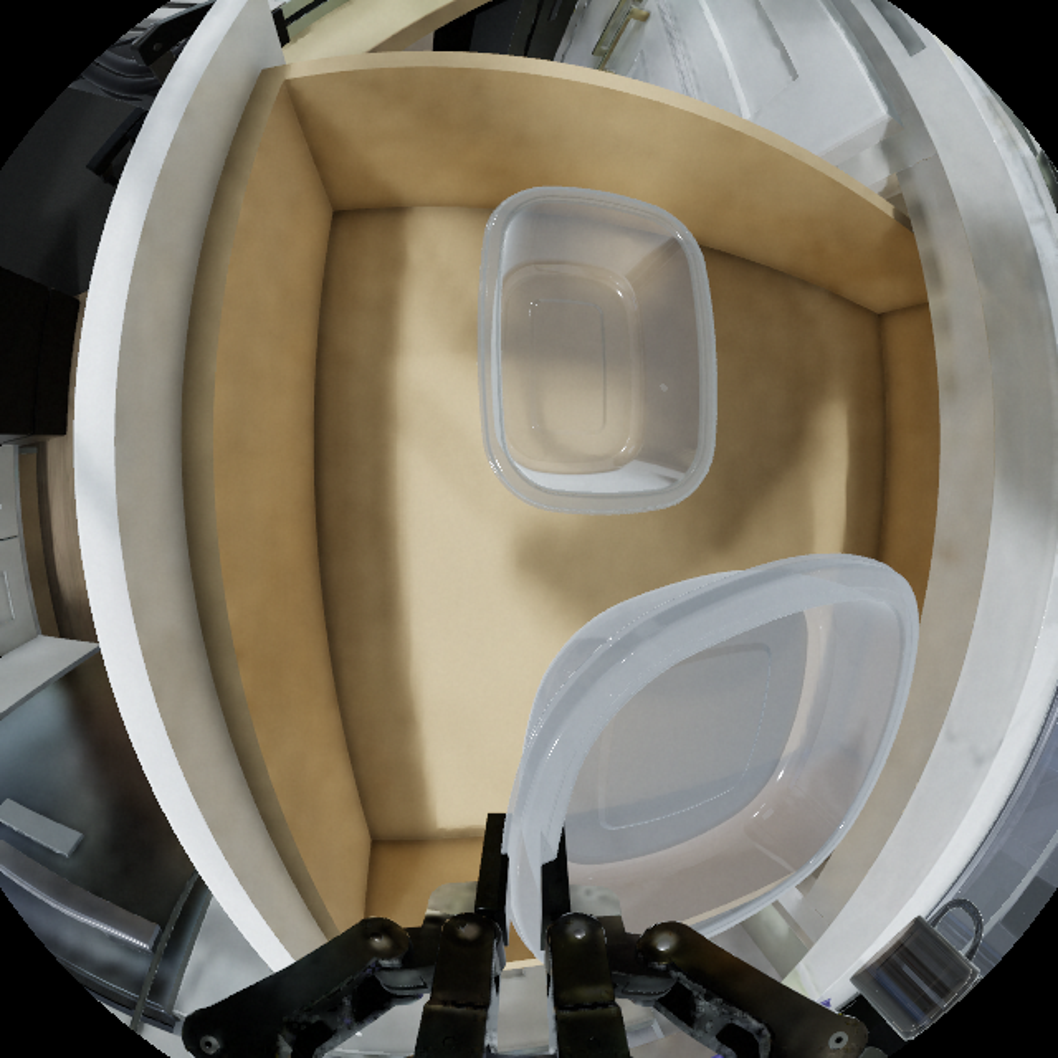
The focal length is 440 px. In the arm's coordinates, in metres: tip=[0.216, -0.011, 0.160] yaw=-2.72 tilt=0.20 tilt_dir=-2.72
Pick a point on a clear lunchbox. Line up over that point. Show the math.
Clear lunchbox: pixel (551, 390)
Going straight down, the gripper lands at: (478, 647)
Gap right in the image ≈ 0.043 m
Gap up in the image ≈ 0.150 m
Image right, in the arm's axes = (cos(yaw), sin(yaw)) = (cos(-2.72), sin(-2.72)) = (-0.912, -0.409)
Image up, in the arm's axes = (-sin(yaw), cos(yaw)) = (0.409, -0.912)
Move = gap right × image right + gap up × image up = 0.043 × (-0.912, -0.409) + 0.150 × (0.409, -0.912) = (0.022, -0.154) m
New position = tip + move = (0.216, -0.011) + (0.022, -0.154) = (0.238, -0.165) m
Distance to move = √(0.022² + (-0.154)²) = 0.156 m
Lined up before moving (within 0.02 m)? 0.156 ≥ 0.02, so no
